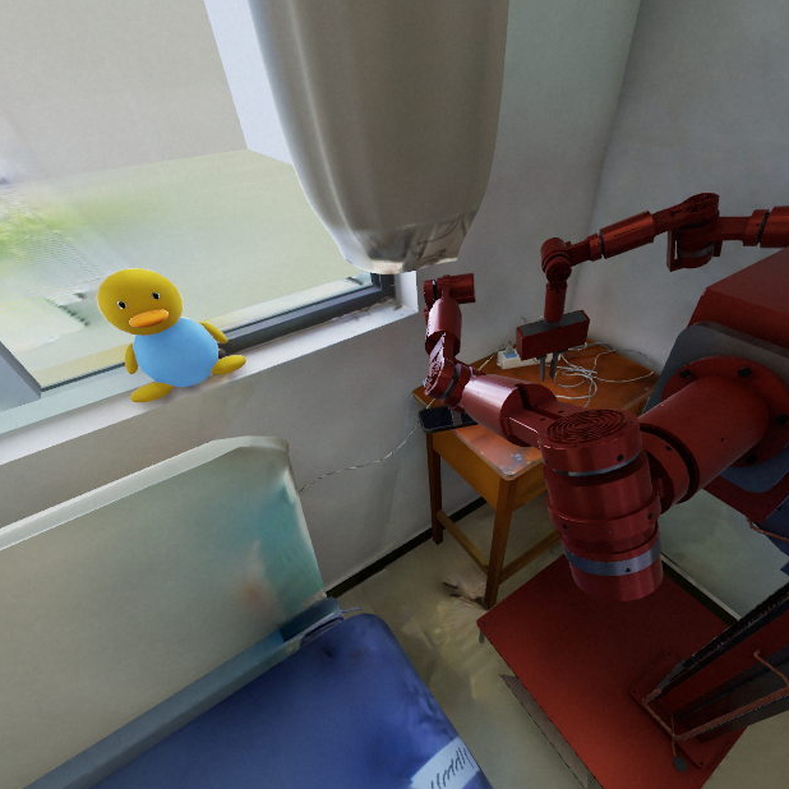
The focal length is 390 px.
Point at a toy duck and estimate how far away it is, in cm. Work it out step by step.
Position in the image: (187, 359)
Edges: (148, 269), (190, 385)
Apparent size = √((190 - 148)² + (385 - 269)²) = 123 px
Physical size ≈ 20.8 cm
Distance = focal length · physical size / apparent size = 390 · 20.8 / 123 = 66.0 cm
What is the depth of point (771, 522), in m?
0.532
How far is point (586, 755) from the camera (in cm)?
91.0
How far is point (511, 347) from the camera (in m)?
1.147
